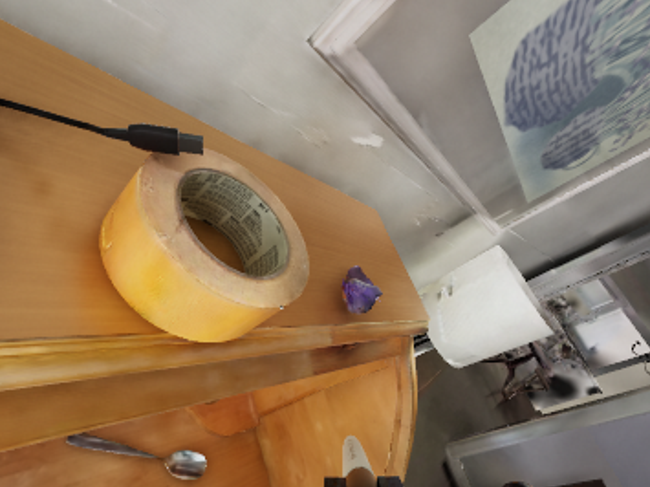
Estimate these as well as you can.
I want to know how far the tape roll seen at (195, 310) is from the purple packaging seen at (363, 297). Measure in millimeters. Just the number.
182
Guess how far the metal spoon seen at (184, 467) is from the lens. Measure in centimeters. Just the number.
51.3
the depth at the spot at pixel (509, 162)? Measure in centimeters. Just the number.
65.9
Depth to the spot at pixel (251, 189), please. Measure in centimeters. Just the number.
23.8
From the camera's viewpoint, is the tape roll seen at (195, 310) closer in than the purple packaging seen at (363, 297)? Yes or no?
yes
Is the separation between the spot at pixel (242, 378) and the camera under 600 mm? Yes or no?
yes
